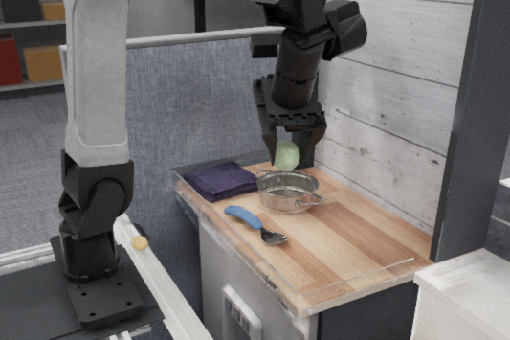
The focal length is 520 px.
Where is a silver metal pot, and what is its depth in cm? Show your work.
Location: (293, 191)
Edges: (258, 191), (315, 191)
Apparent size = 315 − 258 = 57 px
Actual size ≈ 8.7 cm
Depth = focal length × actual size ÷ apparent size = 520 × 8.7 ÷ 57 = 79.4 cm
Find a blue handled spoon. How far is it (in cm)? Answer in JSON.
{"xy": [253, 222], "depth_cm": 73.7}
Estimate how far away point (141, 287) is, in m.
0.607
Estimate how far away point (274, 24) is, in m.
0.676
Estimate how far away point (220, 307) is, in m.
0.879
